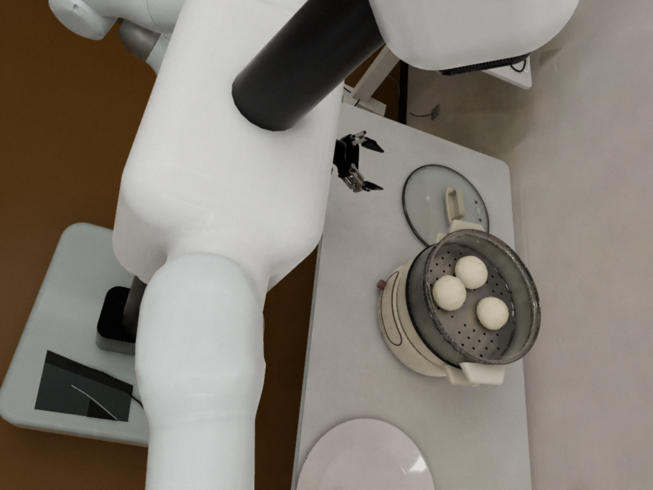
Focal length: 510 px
Check whether the distance from the camera to the cream electric pot at (407, 341) is below 2.9ft.
no
Tell me how far into the scene the white steamed baozi at (493, 309) sits, measured from the camera. A rough figure will do. Tell me briefly.
The white steamed baozi at (493, 309) sits about 4ft away.
What depth would a depth sensor at the camera report for pixel (558, 145)? A rough figure will do. Tell me briefly.
The depth is 5ft.
